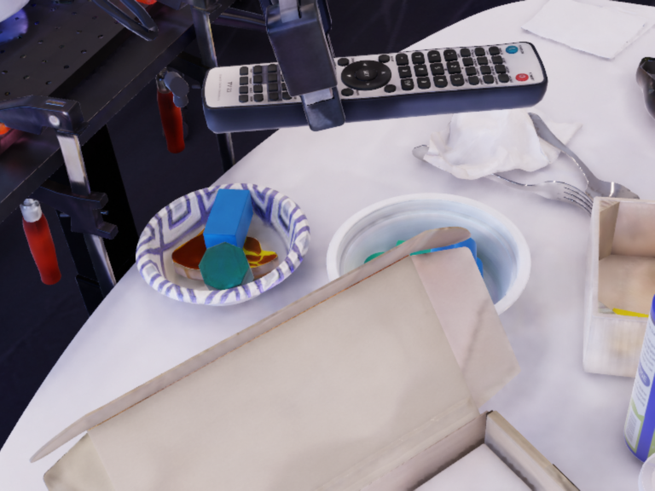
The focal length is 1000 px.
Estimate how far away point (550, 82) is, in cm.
102.2
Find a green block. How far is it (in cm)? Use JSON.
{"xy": [216, 274], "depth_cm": 81.9}
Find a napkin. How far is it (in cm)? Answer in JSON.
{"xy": [599, 26], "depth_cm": 107.2}
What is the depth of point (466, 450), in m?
0.697
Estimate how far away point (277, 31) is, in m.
0.512
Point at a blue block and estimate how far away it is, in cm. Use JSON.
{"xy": [237, 216], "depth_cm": 86.5}
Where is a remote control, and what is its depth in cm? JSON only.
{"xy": [360, 90], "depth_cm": 60.0}
